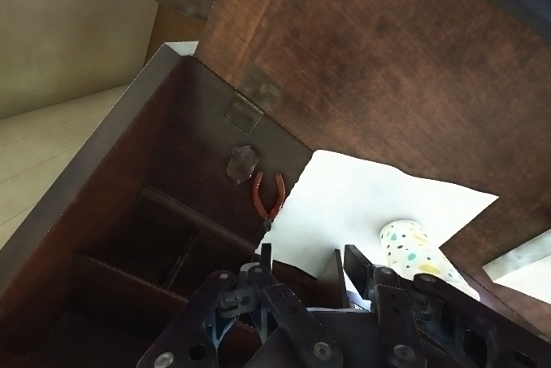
Q1. How wide is the small dark scrap, so I know how far to open the claw? [meters]
A1. about 0.038 m

Q2. What is the depth value of the side cutters? [meters]
A2. about 0.332 m

Q3. What is the direct line distance between the side cutters @ x=277, y=208 and the small dark scrap @ x=242, y=159? [meters]
A3. about 0.096 m

